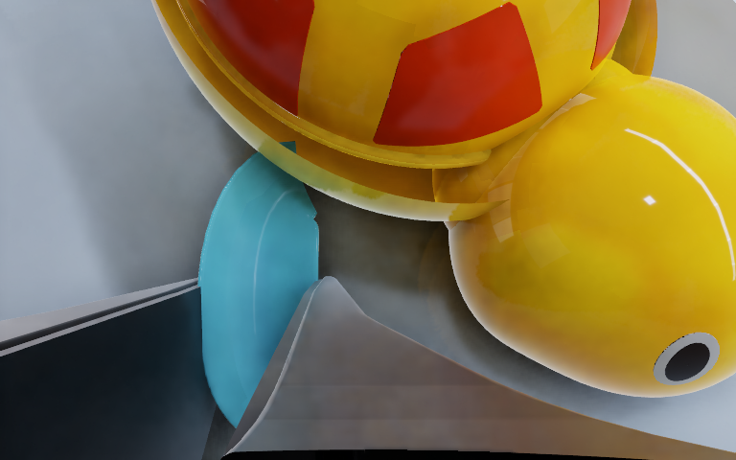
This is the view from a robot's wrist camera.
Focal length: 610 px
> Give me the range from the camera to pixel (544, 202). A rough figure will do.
3 in
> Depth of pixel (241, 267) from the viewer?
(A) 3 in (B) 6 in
(A)
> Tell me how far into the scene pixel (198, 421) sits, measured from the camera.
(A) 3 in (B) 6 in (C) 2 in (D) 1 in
(A)
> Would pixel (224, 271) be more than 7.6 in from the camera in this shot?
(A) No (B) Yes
(A)
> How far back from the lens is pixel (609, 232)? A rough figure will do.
3 in
